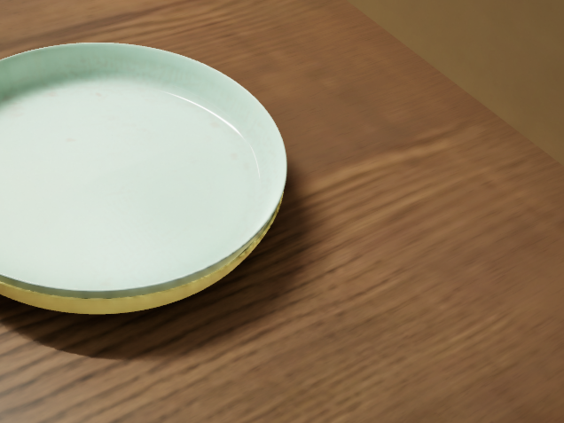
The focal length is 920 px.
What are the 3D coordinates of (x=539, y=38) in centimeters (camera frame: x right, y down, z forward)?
(14.7, -9.9, 53.0)

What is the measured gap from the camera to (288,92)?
1.850 feet

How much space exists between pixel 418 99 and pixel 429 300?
168 millimetres

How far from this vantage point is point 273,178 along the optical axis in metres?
0.47

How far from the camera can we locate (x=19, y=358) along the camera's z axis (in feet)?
1.30

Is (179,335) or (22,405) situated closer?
(22,405)

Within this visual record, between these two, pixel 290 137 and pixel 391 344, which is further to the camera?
pixel 290 137

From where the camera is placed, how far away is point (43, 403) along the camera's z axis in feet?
1.25

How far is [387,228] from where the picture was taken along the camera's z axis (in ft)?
1.59

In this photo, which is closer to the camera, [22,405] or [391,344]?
[22,405]

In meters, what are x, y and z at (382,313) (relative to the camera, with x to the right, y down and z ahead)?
(0.048, 0.049, 0.442)

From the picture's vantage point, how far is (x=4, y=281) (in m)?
0.40

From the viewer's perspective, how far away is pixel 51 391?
385 mm

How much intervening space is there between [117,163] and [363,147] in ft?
0.47

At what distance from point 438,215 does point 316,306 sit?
0.10 m

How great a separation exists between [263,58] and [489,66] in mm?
140

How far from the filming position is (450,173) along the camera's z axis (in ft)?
1.73

